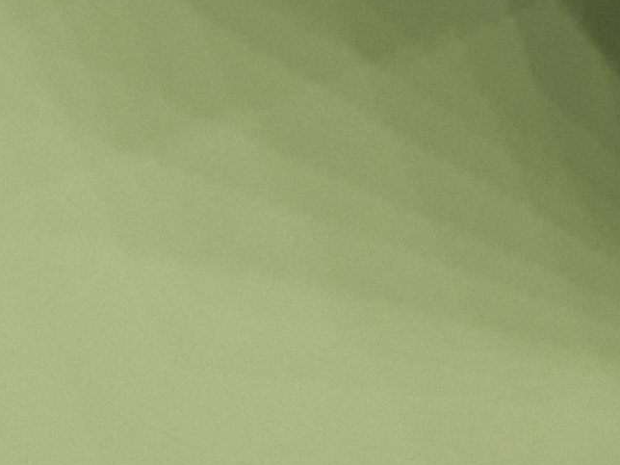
- What's the distance from my viewpoint to the surface at x=236, y=245?
- 1.77 m.
- Need depth of the surface at x=447, y=20 from the camera.
- 1.78 m.
- I'm wondering how far the surface at x=447, y=20 is from the surface at x=126, y=231.
- 0.63 m.
- If I'm looking through this camera, how far away is the surface at x=509, y=112?
- 1.85 m.
- What is the depth value of the surface at x=126, y=231?
- 1.72 m.
- The surface at x=127, y=178 is less than 0.75 m from camera, true?
- No.
- Distance, the surface at x=509, y=112 to the surface at x=236, y=245?
- 0.52 m.
- Along the viewing direction, how far away is the surface at x=240, y=423?
- 1.84 m.
